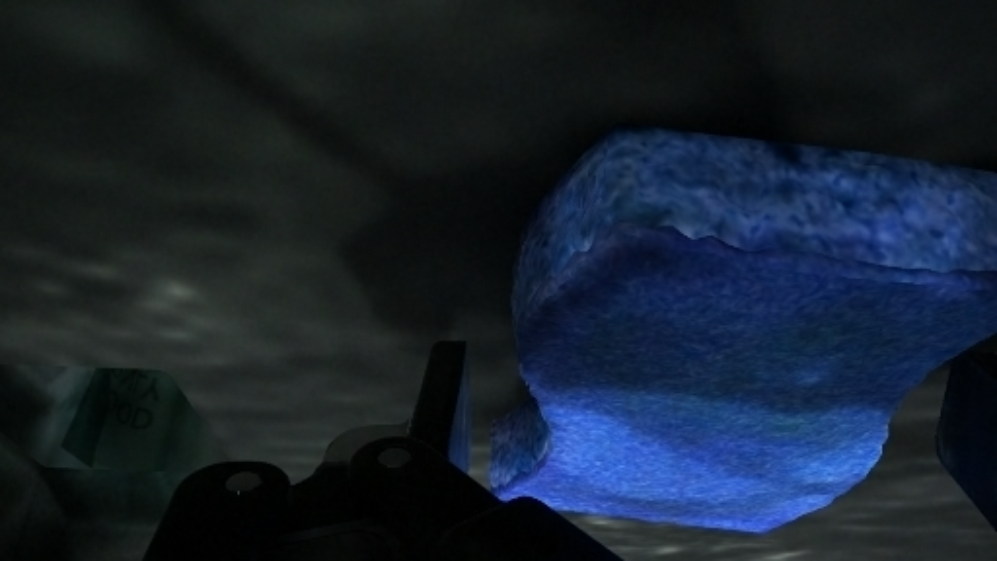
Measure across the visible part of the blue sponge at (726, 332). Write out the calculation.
Real span ≈ 6.7 cm
Opposite edges: (512, 307), (948, 359)
Apparent span = √((948 - 512)² + (359 - 307)²) = 439 px
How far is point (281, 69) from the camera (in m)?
0.110
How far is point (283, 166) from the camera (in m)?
0.127
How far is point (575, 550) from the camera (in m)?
0.088
